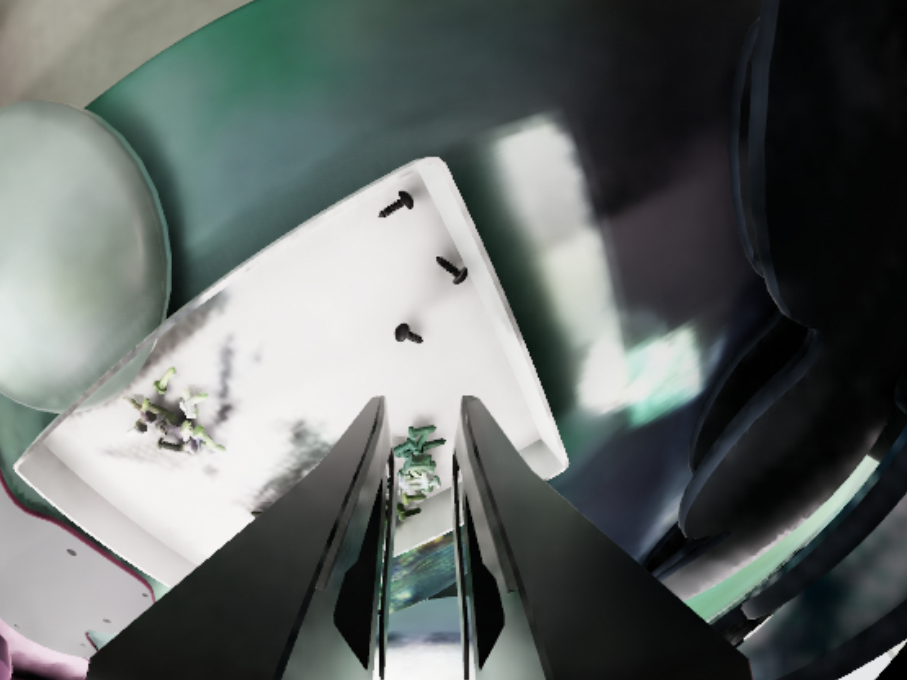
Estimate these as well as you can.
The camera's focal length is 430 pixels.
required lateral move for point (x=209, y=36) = left
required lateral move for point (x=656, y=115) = right
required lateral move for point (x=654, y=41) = right
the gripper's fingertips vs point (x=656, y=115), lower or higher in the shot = lower
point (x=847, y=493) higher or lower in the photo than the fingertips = lower
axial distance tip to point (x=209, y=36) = 1.2 inches
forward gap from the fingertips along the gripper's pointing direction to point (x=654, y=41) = 2.3 inches
